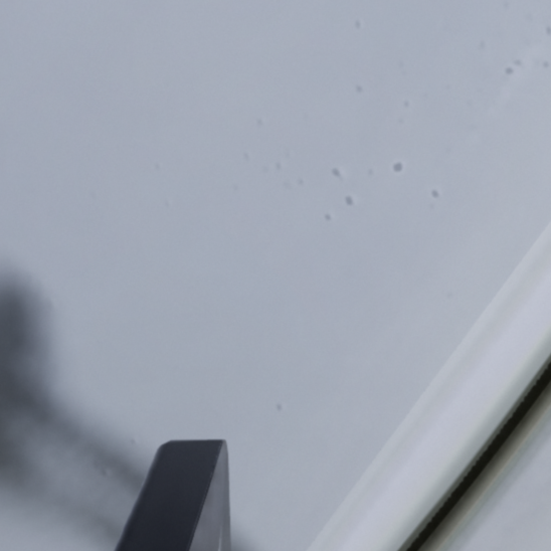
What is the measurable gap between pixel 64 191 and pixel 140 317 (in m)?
0.033

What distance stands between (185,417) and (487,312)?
74mm

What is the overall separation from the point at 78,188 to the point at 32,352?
0.041 metres

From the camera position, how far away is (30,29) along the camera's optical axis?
11.08 inches

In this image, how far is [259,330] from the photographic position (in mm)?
292

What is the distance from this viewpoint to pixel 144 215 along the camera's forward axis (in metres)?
0.289

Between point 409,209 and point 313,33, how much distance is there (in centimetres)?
4.3

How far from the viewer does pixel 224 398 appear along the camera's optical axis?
29.8cm

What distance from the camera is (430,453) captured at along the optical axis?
320mm

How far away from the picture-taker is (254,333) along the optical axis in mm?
292

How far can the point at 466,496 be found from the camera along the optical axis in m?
0.335

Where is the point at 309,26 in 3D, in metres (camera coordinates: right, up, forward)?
(0.007, 0.052, 0.272)

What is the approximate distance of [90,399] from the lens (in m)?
0.302

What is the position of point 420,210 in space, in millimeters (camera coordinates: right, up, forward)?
(32, 14, 280)

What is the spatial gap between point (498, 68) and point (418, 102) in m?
0.018

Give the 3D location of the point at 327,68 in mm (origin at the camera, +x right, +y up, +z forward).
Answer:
(11, 44, 274)

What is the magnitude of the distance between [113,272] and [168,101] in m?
0.041

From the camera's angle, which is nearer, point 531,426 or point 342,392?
point 342,392

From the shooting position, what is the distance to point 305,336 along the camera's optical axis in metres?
0.291
